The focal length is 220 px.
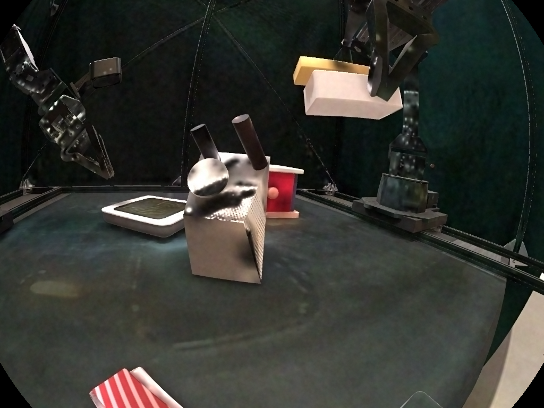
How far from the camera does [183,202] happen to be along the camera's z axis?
15.53 inches

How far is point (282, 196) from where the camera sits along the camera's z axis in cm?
47.2

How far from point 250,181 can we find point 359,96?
0.402 ft

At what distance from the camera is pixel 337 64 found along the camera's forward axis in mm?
118

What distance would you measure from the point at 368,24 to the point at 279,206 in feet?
1.307

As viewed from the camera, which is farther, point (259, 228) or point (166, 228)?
point (166, 228)

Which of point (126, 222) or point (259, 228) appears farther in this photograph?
point (126, 222)

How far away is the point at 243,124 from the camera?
0.561ft

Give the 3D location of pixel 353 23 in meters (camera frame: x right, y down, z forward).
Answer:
(0.083, -0.184, 0.155)

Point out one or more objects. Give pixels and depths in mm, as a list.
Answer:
- white kitchen scale (154,208): 329 mm
- knife handle (245,137): 180 mm
- holder (240,199): 190 mm

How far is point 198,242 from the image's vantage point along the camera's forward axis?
192mm

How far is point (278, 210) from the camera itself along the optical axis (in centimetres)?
47.6

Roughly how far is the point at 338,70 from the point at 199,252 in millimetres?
192

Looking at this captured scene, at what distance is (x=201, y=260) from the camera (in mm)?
203

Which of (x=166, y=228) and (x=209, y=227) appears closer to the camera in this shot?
(x=209, y=227)

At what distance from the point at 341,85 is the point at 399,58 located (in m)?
0.049

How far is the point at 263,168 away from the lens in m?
0.206

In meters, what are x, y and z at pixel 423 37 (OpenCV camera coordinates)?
(0.100, -0.110, 0.088)
